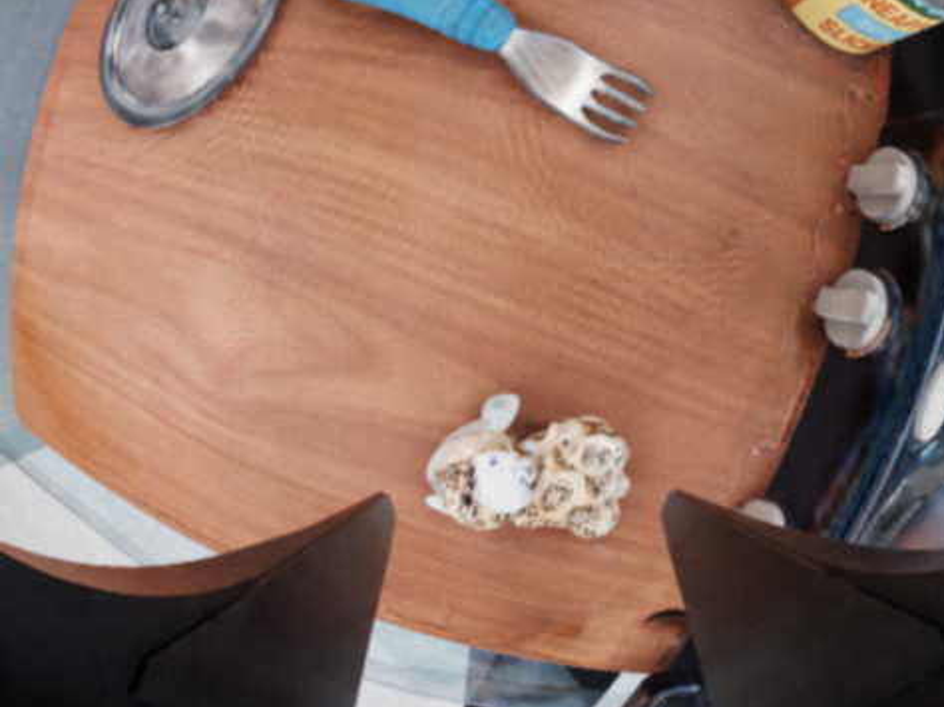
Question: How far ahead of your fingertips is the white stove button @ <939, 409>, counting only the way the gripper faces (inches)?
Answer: It's 0.4in.

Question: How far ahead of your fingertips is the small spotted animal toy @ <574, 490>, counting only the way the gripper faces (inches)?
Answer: It's 0.6in.

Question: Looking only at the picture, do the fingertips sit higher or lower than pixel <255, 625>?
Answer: The fingertips are higher in the picture.

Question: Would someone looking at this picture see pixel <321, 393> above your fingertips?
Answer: Yes.

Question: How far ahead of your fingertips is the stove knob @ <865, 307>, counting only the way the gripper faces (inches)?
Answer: It's 1.4in.

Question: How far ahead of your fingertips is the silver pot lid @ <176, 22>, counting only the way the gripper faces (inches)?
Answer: It's 4.1in.

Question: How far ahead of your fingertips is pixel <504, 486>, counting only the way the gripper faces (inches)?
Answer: It's 0.4in.

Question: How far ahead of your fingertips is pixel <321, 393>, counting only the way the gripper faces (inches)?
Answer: It's 1.9in.

